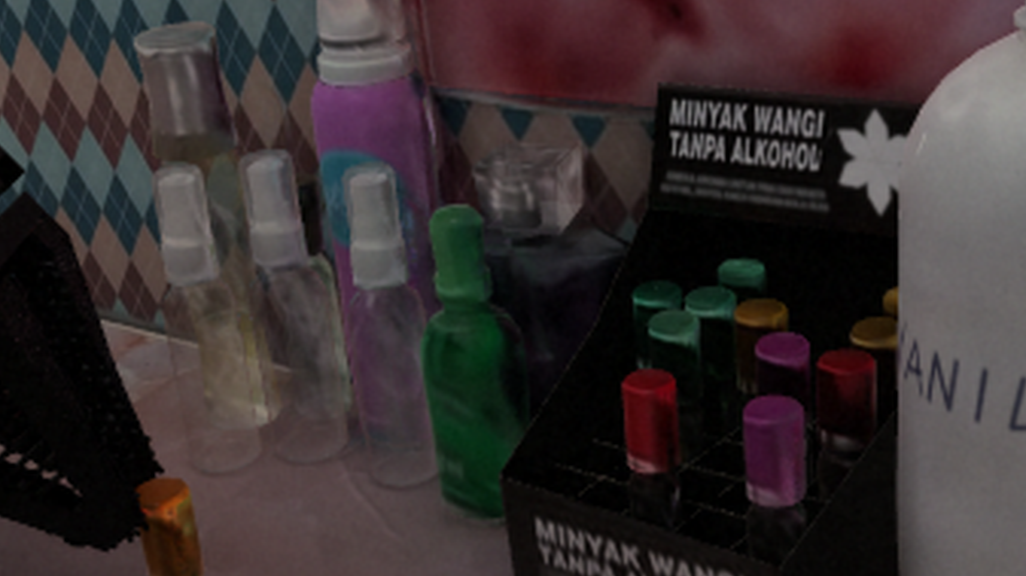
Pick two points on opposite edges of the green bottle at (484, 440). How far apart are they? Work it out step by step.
True size ~ 8.1 cm
Opposite edges: (464, 304), (497, 521)
Size in the image = sqrt((497 - 464)**2 + (521 - 304)**2) = 219 px
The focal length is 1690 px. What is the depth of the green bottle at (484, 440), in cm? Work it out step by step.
Distance from the camera = focal length * true size / size in the image = 1690 * 8.1 / 219 = 62.5 cm
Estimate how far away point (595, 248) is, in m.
0.60
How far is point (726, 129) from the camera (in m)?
0.55
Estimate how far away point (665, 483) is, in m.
0.51
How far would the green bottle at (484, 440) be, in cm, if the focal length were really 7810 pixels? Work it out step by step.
Distance from the camera = focal length * true size / size in the image = 7810 * 8.1 / 219 = 288.9 cm
